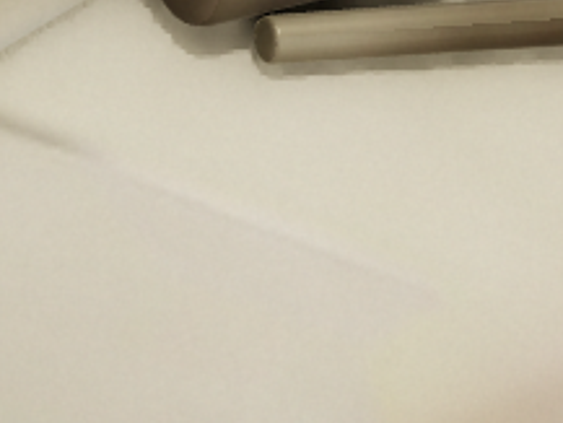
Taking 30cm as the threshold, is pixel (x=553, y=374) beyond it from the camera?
no
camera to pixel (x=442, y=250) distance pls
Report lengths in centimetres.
21.2cm
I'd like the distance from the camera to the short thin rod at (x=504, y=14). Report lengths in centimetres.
24.1cm
